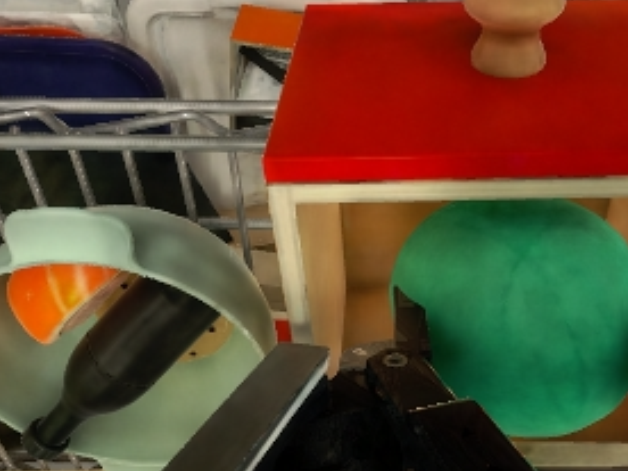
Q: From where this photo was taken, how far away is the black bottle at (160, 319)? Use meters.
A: It's roughly 0.242 m from the lens.
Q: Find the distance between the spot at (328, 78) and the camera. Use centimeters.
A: It's roughly 16.2 cm from the lens.
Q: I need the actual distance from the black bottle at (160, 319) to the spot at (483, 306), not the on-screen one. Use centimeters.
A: About 13.7 cm.
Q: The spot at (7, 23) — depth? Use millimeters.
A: I'd say 656 mm.
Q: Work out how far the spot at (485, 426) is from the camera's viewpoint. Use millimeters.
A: Maybe 95 mm.
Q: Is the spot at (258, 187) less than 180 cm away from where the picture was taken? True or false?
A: True.
